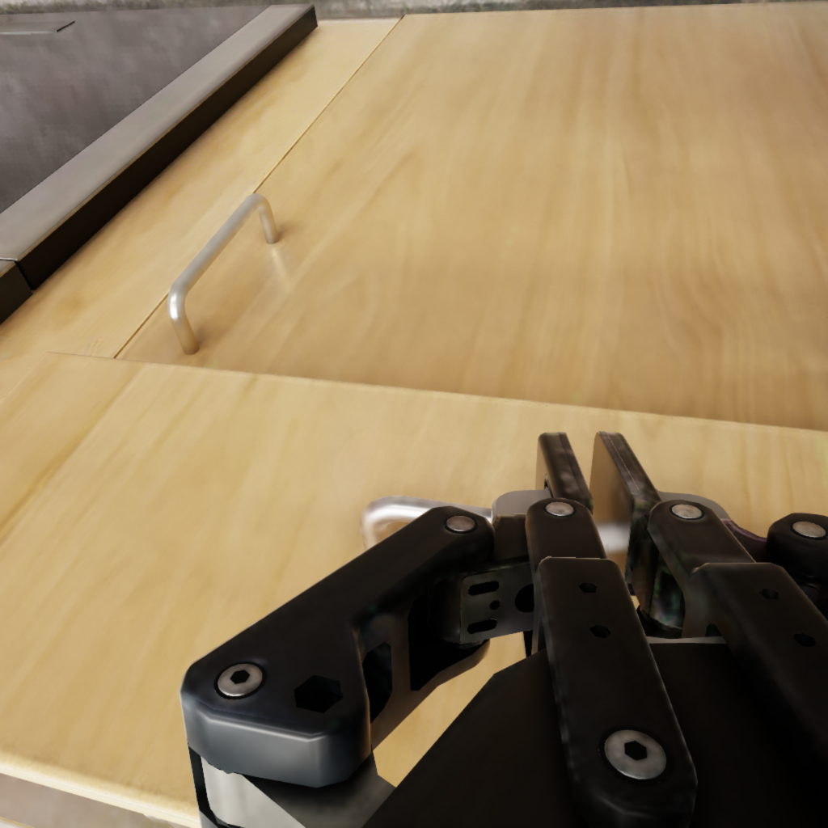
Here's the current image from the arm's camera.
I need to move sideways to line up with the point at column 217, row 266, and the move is 16 cm to the left.
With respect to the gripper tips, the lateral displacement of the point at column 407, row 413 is 5 cm to the left.
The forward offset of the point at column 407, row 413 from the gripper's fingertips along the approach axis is 7 cm.
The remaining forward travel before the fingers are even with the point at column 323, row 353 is 16 cm.
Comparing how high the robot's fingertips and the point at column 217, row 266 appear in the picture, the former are lower.
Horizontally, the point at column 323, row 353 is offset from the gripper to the left.
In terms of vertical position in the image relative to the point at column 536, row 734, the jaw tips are further up.
